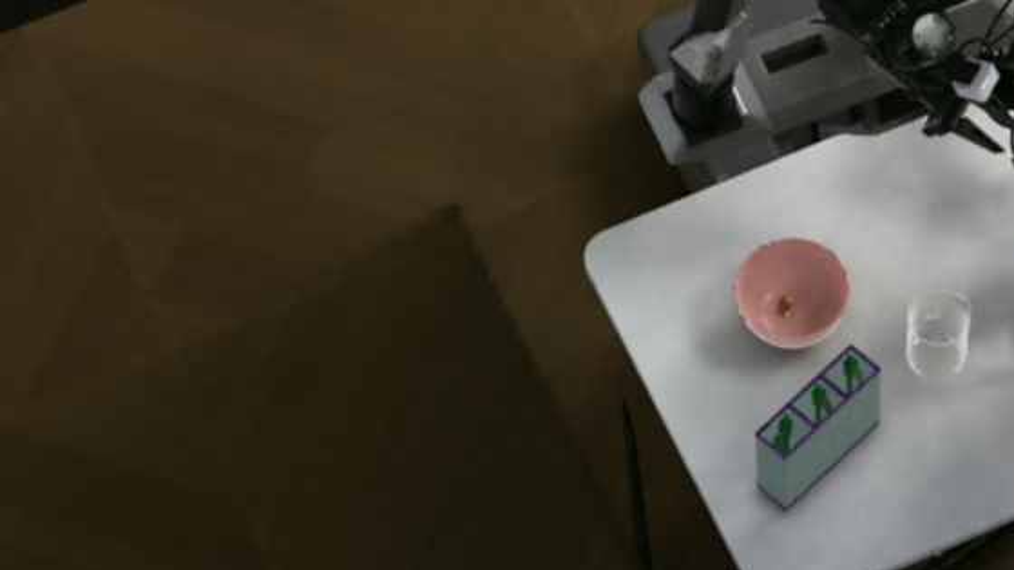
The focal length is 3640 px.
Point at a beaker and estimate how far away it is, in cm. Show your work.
Location: (940, 330)
Edges: (938, 289), (938, 379)
Apparent span = 379 - 289 = 90 px
Actual span: about 11.8 cm
Distance from the camera = focal length * actual span / apparent span = 3640 * 11.8 / 90 = 477.2 cm
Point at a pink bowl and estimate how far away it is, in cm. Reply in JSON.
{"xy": [806, 288], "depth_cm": 466.4}
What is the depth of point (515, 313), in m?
5.534
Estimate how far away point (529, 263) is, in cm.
557.2
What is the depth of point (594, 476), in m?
5.409
